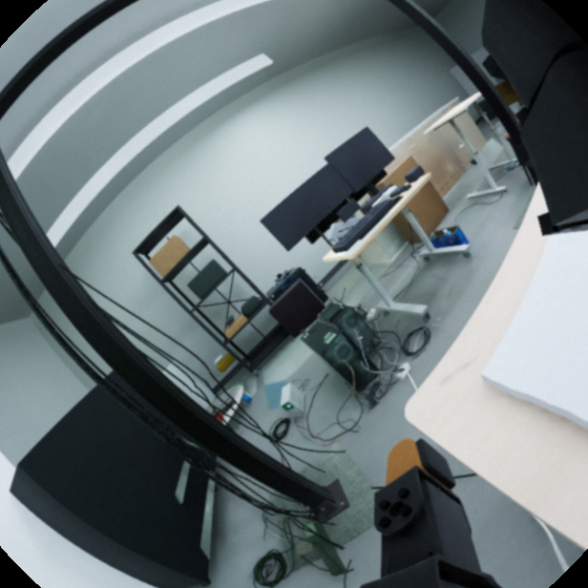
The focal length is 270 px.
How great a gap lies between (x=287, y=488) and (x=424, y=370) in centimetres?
81.9

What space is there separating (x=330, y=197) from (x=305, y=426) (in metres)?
1.40

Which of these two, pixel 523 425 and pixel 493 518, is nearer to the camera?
pixel 523 425

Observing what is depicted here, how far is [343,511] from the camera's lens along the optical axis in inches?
31.96

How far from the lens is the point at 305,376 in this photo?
2.00 metres

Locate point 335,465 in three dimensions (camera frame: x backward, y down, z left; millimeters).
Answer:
(-1064, 807, -195)

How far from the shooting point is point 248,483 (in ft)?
4.46

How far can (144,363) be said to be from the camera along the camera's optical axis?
70.9cm

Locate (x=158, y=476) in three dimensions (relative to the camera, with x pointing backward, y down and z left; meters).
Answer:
(-1.135, 1.045, 0.777)

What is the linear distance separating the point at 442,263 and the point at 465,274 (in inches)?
12.40

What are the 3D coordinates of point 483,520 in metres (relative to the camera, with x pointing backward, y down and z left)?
(-0.427, 0.659, -0.553)

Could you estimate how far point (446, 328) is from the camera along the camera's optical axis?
48.82 inches

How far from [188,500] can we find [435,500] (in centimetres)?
170.8

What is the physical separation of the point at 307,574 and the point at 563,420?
109.6cm

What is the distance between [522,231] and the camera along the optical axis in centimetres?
35.9

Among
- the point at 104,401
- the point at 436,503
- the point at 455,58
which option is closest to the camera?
the point at 436,503

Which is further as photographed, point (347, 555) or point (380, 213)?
point (380, 213)

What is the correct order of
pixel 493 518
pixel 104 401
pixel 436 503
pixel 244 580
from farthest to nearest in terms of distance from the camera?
pixel 104 401 → pixel 244 580 → pixel 493 518 → pixel 436 503

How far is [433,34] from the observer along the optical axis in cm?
80.5

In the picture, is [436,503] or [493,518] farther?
[493,518]

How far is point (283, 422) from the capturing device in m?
1.65

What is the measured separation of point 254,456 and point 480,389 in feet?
2.52

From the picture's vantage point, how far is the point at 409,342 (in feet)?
4.50
